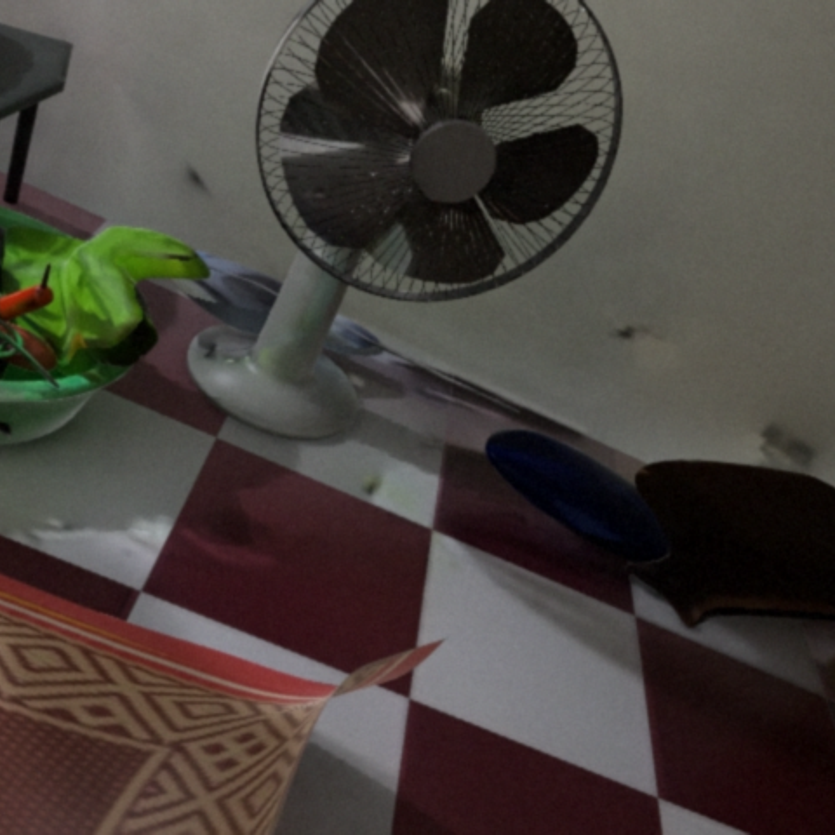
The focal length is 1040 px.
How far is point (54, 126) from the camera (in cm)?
161.8
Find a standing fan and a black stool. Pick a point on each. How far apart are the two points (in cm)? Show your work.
Standing fan: pixel (352, 127), depth ≈ 122.0 cm
Black stool: pixel (30, 58), depth ≈ 139.2 cm
Offset across the image ≈ 46.5 cm
Depth offset = 139.2 − 122.0 = 17.2 cm
Straight-line distance = √(offset across the image² + depth offset²) = √(46.5² + 17.2²) = 49.6 cm
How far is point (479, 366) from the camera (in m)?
1.765
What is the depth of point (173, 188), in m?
1.653
